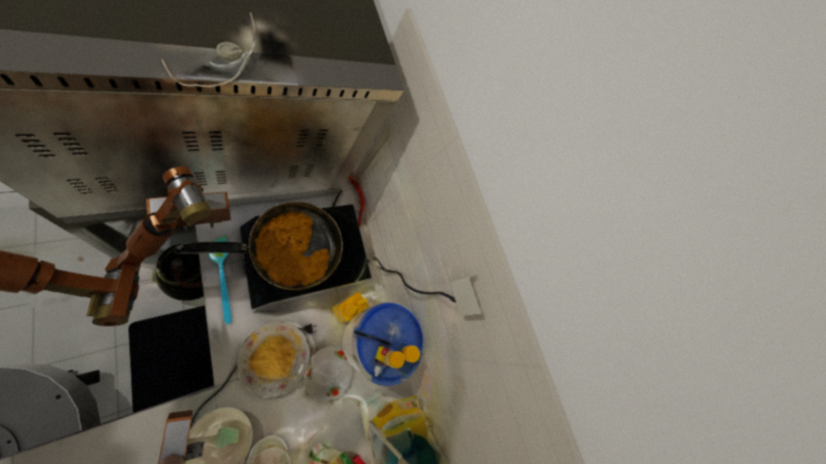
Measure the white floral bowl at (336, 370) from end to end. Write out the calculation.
Actual span ≈ 14.6 cm
Edges: (307, 367), (350, 380)
Apparent span = √((350 − 307)² + (380 − 367)²) = 45 px
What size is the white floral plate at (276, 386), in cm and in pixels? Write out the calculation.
Actual span ≈ 20.5 cm
Edges: (249, 335), (297, 383)
Apparent span = √((297 − 249)² + (383 − 335)²) = 68 px
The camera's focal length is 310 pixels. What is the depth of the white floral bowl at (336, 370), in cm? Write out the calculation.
Distance = focal length × actual span ÷ apparent span = 310 × 14.6 ÷ 45 = 100.6 cm
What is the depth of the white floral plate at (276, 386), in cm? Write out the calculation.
Distance = focal length × actual span ÷ apparent span = 310 × 20.5 ÷ 68 = 93.5 cm
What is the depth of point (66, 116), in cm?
53.9
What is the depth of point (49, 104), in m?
0.508
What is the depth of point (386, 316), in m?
0.956
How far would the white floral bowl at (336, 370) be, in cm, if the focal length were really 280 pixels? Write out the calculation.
Distance = focal length × actual span ÷ apparent span = 280 × 14.6 ÷ 45 = 90.8 cm
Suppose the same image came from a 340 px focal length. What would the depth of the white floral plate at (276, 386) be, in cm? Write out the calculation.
Distance = focal length × actual span ÷ apparent span = 340 × 20.5 ÷ 68 = 102.5 cm
